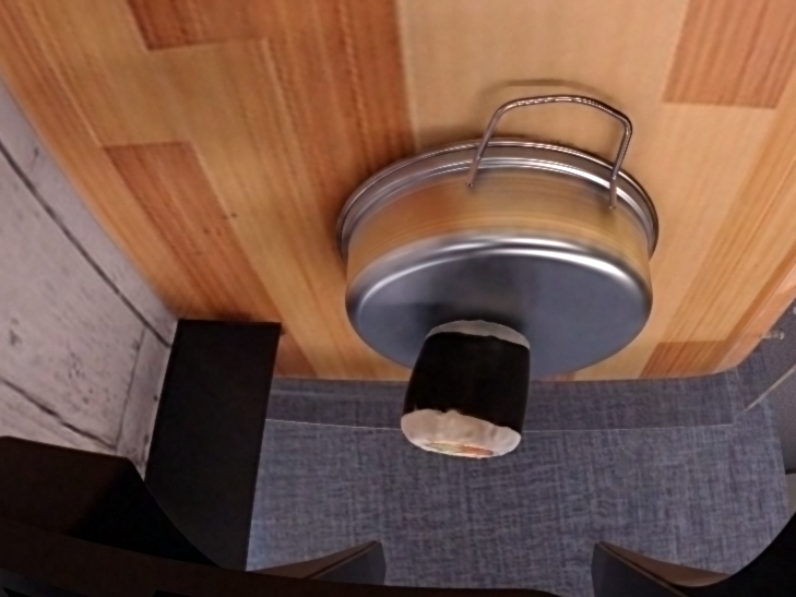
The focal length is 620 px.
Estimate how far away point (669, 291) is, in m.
0.213
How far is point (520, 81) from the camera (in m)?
0.134
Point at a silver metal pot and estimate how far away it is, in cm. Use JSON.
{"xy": [467, 233], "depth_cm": 13.9}
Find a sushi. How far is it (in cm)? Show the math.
Pixel: (451, 401)
Endpoints: (410, 376), (528, 399)
Size in pixels = sqrt((528 - 410)^2 + (399 - 376)^2) = 120 px
Real size ≈ 3.2 cm
Depth = focal length * real size / size in pixels = 620 * 3.2 / 120 = 16.5 cm
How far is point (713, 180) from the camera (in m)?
0.162
